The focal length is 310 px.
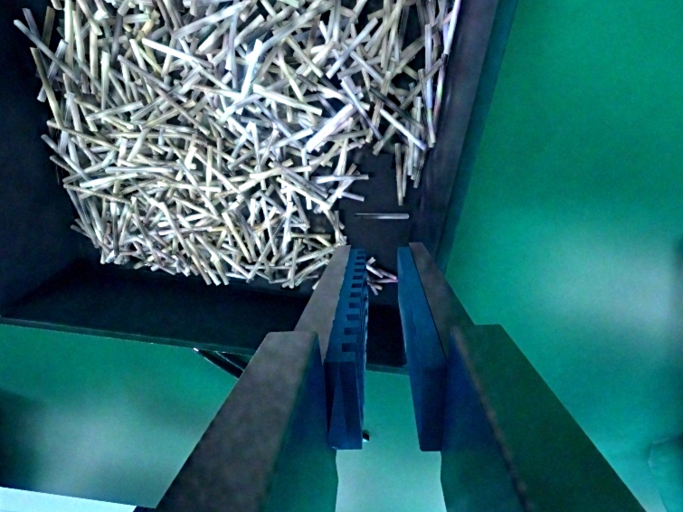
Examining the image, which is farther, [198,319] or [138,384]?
[138,384]

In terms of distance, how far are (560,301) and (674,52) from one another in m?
0.11

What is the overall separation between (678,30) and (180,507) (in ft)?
0.63

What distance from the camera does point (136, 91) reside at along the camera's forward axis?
0.14 meters

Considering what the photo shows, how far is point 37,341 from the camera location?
197 mm

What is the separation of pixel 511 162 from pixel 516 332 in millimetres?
90

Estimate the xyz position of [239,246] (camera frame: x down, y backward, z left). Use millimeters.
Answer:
(-3, -155, 46)

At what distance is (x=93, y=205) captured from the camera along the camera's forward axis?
0.510 feet

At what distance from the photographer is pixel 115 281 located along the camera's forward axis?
0.551ft

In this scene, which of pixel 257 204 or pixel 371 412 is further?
pixel 371 412

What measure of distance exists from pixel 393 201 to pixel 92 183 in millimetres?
126

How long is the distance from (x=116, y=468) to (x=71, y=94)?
0.800 feet

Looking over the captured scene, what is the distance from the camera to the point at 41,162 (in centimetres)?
15.1

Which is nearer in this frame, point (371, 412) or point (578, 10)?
point (578, 10)

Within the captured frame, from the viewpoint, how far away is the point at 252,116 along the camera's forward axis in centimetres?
13.8

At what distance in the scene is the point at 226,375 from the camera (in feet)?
0.63

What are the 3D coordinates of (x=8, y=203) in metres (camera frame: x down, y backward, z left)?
(-0.019, -0.141, 0.128)

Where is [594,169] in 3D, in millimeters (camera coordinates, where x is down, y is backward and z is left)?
(-37, -132, -112)

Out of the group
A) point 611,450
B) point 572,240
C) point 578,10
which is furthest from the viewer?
point 611,450

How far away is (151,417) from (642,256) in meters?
0.30

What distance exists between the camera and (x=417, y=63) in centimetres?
12.6

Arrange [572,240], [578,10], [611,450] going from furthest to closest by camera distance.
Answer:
[611,450] > [572,240] > [578,10]

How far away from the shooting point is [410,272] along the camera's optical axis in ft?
0.21
